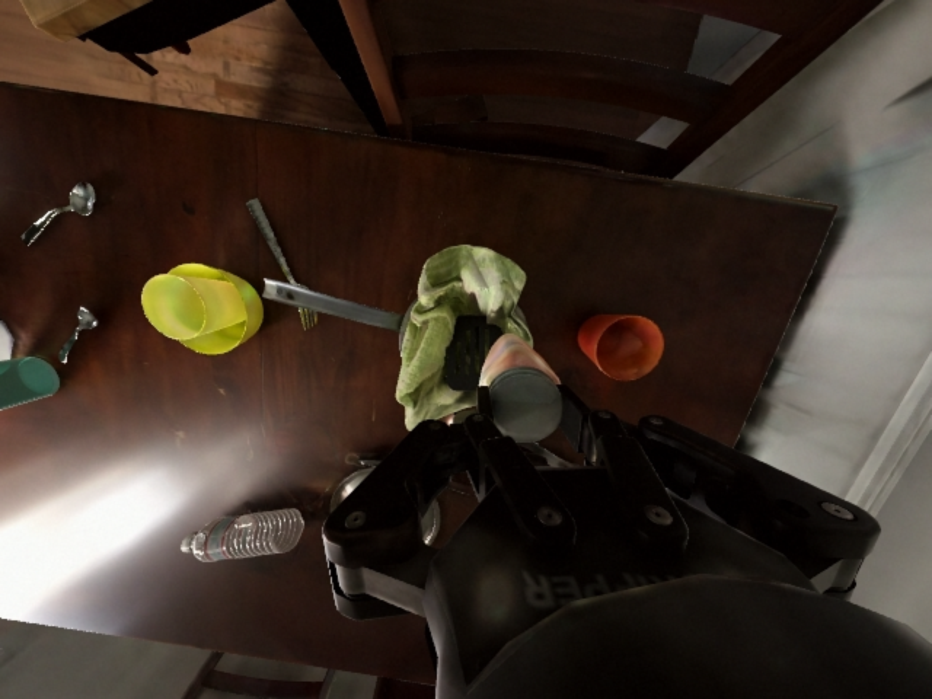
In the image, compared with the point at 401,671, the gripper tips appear higher.
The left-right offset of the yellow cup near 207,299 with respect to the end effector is 337 millimetres left.
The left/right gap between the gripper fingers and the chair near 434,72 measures 66 millimetres left.
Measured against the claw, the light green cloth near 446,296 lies left.
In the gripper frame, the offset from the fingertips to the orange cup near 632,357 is 184 millimetres right, 31 millimetres down and 190 millimetres forward.
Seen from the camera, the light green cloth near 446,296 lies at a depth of 307 millimetres.
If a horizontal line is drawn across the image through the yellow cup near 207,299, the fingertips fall below it.
